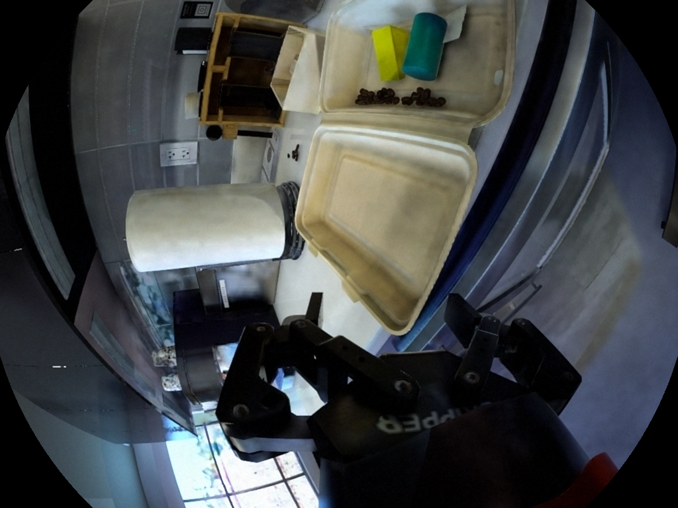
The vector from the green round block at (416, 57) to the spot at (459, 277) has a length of 21 cm.
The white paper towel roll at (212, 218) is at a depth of 35 cm.
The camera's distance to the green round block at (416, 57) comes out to 14 cm.
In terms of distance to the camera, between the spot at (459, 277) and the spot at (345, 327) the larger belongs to the spot at (345, 327).
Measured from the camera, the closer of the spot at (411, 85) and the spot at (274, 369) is the spot at (274, 369).
